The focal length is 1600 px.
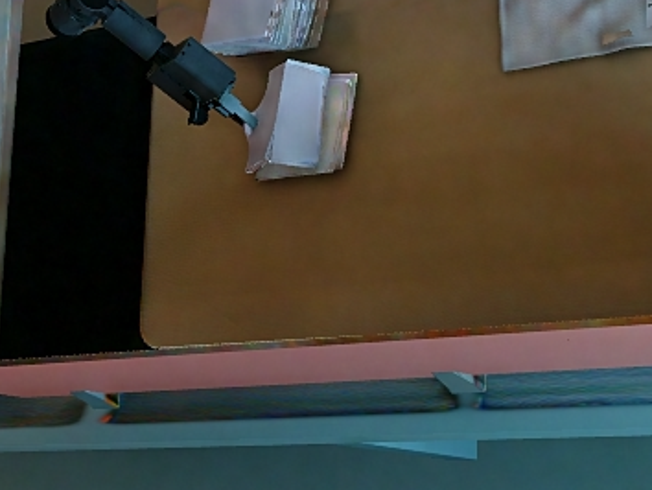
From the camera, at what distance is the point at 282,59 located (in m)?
2.379

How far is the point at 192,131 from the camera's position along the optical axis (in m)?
2.449

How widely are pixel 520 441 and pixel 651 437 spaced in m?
0.243

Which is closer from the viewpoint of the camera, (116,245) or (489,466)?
(116,245)

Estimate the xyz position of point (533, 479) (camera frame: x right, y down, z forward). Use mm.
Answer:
(363, 411, 2853)

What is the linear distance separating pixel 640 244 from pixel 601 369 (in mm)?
172

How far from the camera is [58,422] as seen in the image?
2428 millimetres

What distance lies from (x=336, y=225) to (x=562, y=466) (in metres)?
0.795

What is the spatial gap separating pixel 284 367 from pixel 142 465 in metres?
1.407

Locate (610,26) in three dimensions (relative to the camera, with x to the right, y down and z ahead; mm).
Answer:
(372, -285, 2088)

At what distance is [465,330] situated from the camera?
170.1cm

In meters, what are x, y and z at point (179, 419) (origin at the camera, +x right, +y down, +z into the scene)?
(-0.210, 0.248, 2.303)

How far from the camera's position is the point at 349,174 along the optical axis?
89.70 inches

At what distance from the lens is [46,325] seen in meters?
2.694

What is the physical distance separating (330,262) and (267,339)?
0.147 m

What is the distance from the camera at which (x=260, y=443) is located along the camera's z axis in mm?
2432

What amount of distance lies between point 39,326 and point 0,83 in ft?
1.366

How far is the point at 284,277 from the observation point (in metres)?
2.308

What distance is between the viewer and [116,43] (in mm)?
2721
